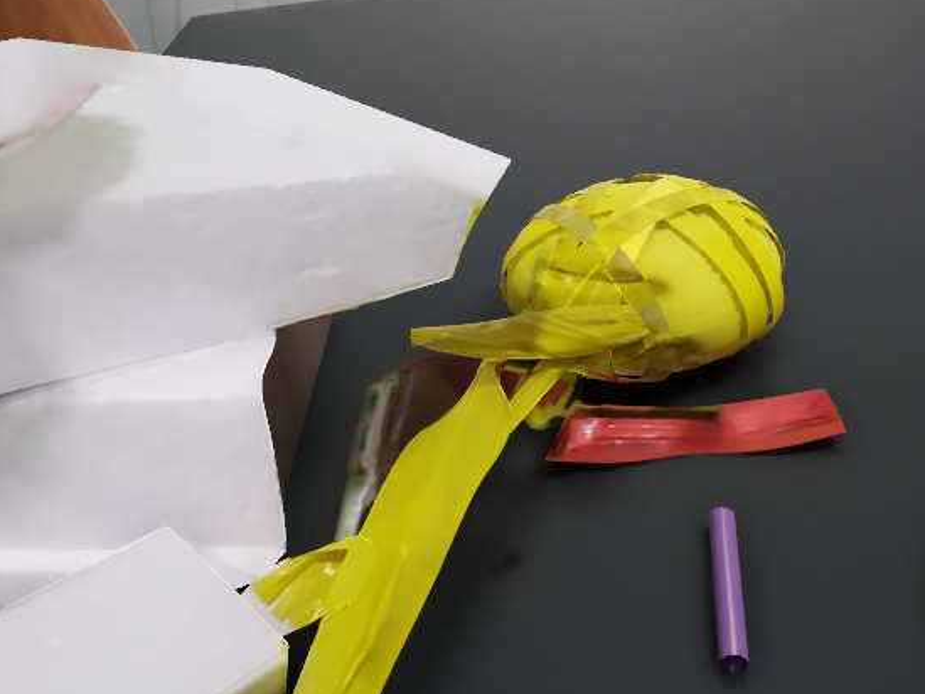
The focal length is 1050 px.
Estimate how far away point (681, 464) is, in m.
0.32
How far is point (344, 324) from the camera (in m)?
0.41
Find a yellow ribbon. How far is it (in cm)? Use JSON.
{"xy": [551, 368], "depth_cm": 31.5}
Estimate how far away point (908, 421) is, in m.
0.32
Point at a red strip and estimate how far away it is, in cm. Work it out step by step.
Position in the image: (718, 435)
Endpoints: (556, 436), (840, 418)
Size in pixels = sqrt((840 - 556)^2 + (436 - 418)^2) = 285 px
Real size ≈ 8.6 cm
Distance from the camera = focal length * real size / size in pixels = 1050 * 8.6 / 285 = 31.7 cm
